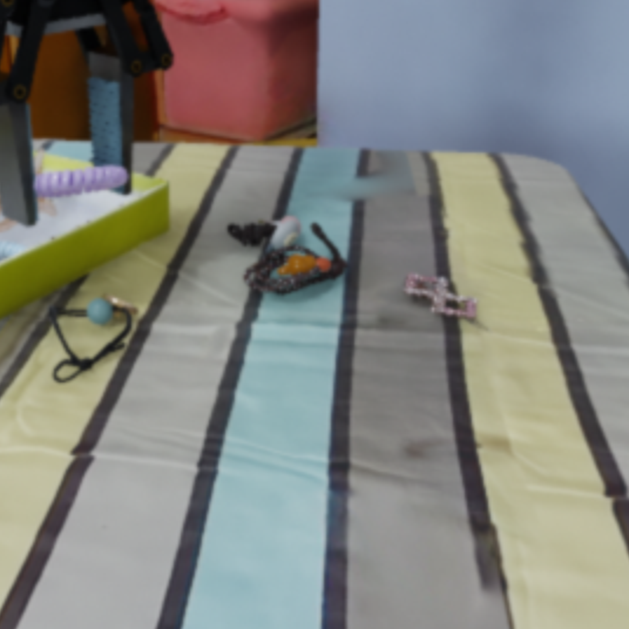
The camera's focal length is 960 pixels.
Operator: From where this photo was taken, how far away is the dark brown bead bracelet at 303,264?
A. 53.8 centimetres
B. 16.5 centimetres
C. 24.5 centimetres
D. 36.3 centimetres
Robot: A
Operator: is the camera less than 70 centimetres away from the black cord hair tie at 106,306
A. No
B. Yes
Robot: B
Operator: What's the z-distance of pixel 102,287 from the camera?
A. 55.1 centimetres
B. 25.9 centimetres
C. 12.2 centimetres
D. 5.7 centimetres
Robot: A
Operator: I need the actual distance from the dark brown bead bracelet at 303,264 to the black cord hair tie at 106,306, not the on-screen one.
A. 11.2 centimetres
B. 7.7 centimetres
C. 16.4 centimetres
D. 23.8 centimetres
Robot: A
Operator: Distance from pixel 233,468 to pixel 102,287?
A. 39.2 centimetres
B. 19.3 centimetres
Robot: B
